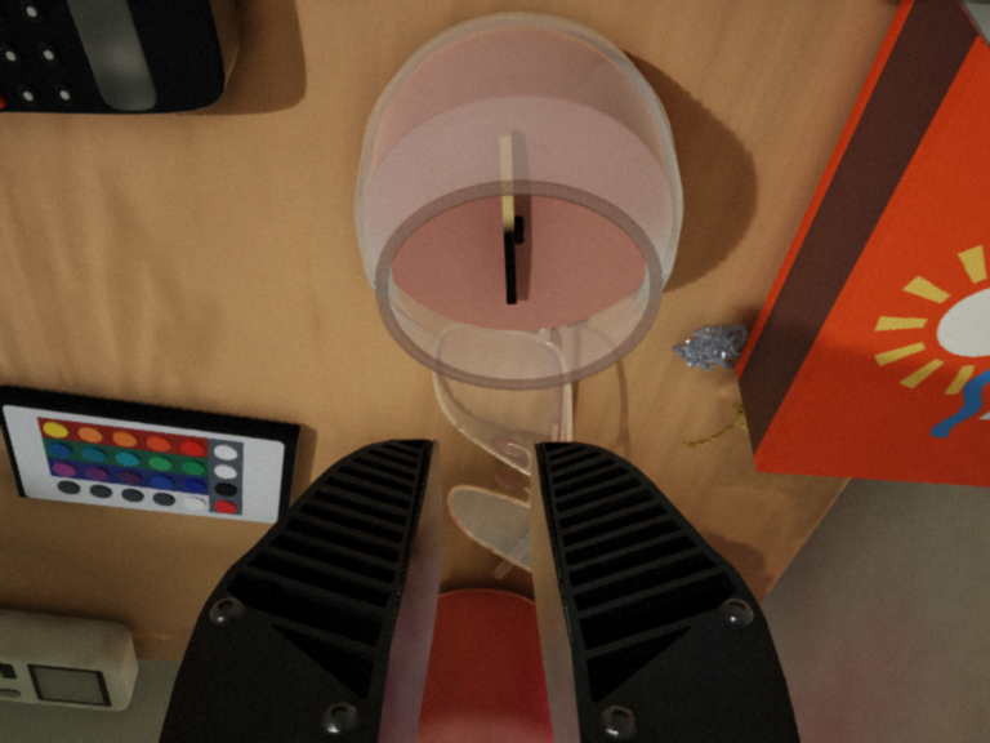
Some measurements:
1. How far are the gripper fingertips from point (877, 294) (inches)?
4.2
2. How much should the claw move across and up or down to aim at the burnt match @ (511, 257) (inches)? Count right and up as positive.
(+0.2, +0.5)
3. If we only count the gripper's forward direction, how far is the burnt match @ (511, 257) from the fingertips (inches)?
2.4
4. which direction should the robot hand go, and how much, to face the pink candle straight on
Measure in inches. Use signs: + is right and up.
(+0.6, +1.7)
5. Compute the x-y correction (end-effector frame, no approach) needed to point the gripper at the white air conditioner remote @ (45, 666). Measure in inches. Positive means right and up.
(-7.5, -8.7)
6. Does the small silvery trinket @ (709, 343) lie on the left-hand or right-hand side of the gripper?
right
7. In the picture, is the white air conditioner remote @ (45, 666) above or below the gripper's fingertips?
below
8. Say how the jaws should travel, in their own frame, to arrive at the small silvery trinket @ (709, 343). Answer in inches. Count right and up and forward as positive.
(+2.5, -1.5, +4.5)
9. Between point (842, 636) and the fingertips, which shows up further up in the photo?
the fingertips
